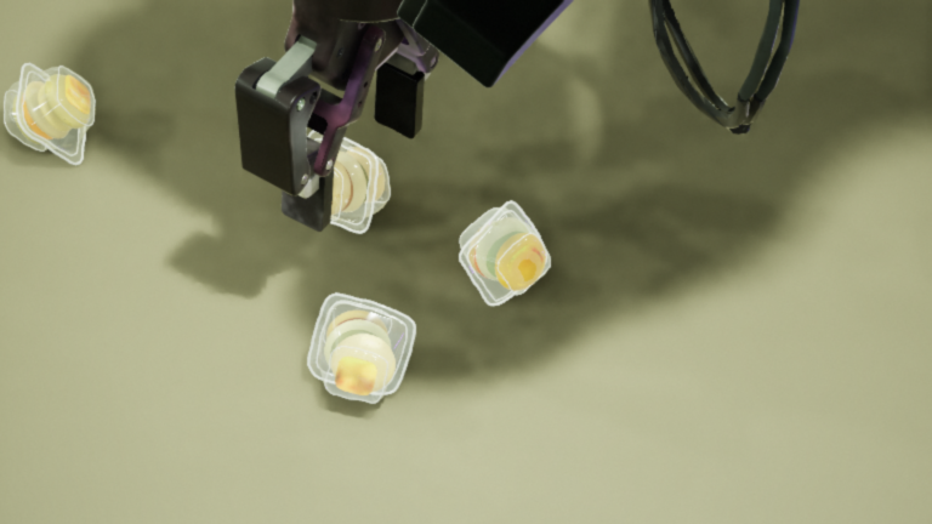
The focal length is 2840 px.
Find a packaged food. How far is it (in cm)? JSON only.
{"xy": [341, 347], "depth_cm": 116.7}
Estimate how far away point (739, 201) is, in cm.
128.3
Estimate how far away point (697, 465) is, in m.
1.181
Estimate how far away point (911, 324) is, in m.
1.241
